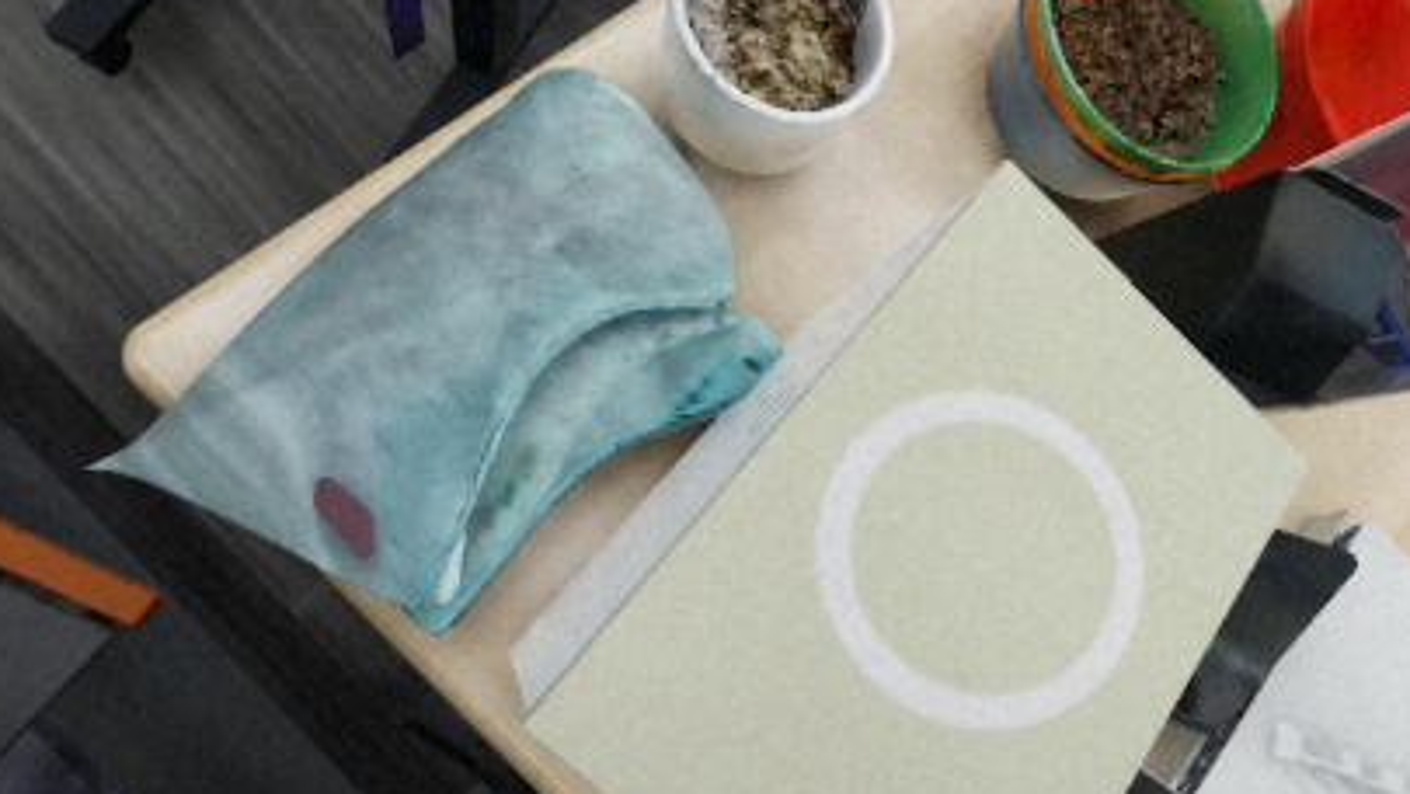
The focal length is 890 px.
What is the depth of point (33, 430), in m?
1.087
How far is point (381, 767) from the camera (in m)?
1.181
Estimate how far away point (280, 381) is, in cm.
26.1
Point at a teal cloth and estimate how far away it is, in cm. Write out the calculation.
Position in the image: (541, 228)
Endpoints: (265, 536), (702, 186)
Size in the image = sqrt((702 - 265)^2 + (536 - 186)^2) = 560 px
Actual size ≈ 17.8 cm
Distance = focal length * actual size / size in the image = 890 * 17.8 / 560 = 28.3 cm
